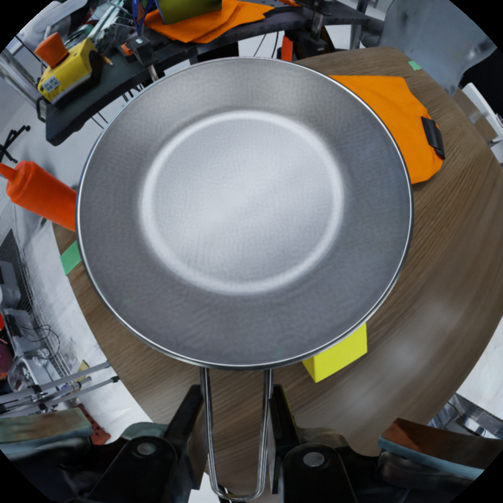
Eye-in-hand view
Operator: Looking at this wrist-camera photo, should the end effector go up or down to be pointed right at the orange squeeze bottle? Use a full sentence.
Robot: Pointing the TCP at the orange squeeze bottle means moving it in the image up.
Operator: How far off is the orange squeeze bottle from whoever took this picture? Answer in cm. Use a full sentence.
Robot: The z-distance from the camera to the orange squeeze bottle is 9.6 centimeters.
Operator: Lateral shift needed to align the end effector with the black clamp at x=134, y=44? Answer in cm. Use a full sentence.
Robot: Laterally, the black clamp at x=134, y=44 lies away from the gripper tips by 11.5 centimeters to the left.
